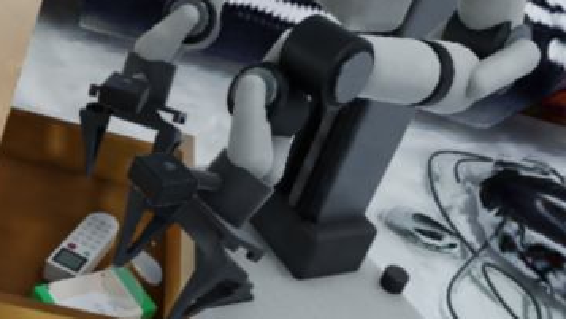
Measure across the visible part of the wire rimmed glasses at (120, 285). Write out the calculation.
True size ≈ 5.3 cm
Opposite edges: (106, 269), (138, 306)
Size in pixels = √((138 - 106)² + (306 - 269)²) = 49 px
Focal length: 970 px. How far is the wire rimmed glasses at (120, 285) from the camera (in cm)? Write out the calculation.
Depth = focal length · true size / size in pixels = 970 · 5.3 / 49 = 104.9 cm
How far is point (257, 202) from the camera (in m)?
0.823
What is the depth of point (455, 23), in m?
1.003
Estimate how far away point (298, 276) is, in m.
1.441
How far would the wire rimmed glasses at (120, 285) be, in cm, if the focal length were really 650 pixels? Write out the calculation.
Depth = focal length · true size / size in pixels = 650 · 5.3 / 49 = 70.3 cm
